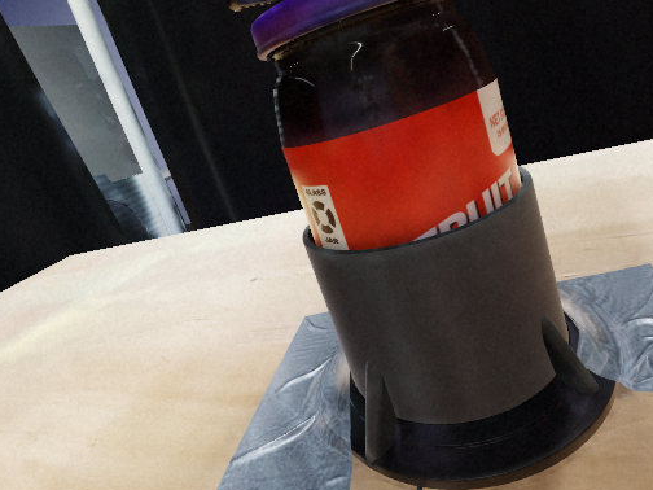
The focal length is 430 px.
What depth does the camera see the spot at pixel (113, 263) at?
Approx. 523mm
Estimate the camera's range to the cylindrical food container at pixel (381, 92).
Approx. 103mm
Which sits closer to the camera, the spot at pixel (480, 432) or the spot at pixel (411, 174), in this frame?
The spot at pixel (411, 174)
